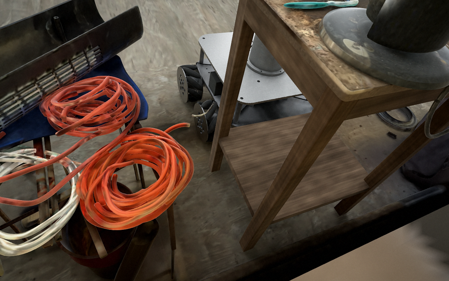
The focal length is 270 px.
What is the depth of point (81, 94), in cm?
52.2
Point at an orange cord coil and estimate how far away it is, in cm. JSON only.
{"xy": [168, 172], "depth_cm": 43.2}
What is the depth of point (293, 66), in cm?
49.5
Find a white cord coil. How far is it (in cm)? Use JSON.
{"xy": [23, 248], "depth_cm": 33.2}
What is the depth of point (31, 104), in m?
0.43
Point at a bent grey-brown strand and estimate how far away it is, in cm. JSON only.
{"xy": [445, 90], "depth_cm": 44.9}
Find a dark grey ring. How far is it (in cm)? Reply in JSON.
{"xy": [403, 126], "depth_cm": 151.5}
